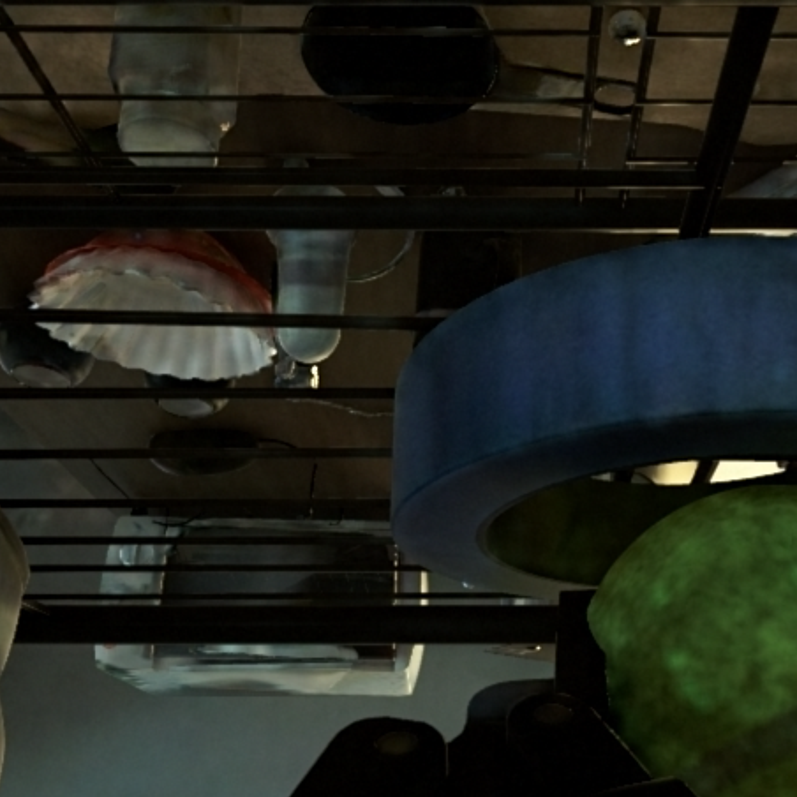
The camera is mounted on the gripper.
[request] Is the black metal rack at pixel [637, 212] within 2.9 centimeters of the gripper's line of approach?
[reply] no
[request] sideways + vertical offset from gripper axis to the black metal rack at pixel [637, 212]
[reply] 0.3 centimeters to the left, then 5.9 centimeters up
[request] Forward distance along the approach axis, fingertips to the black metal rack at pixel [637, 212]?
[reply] 26.8 centimeters
